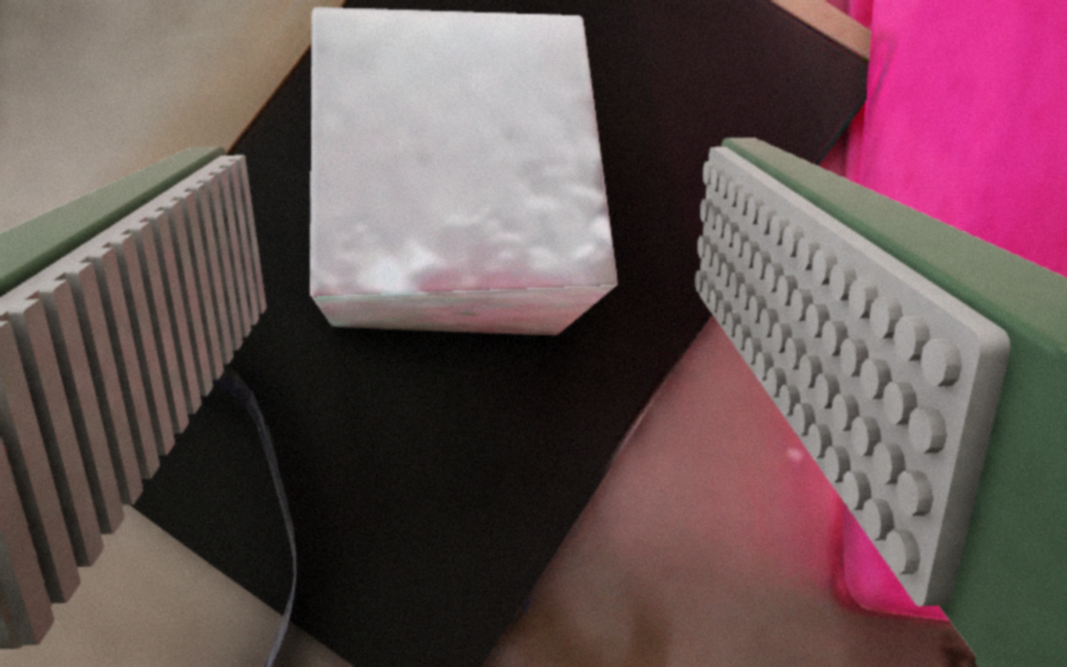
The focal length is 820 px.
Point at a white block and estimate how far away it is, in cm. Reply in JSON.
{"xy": [503, 134], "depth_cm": 13.9}
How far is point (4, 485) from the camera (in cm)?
5.4
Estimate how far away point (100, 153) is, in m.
0.19
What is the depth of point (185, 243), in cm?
8.7
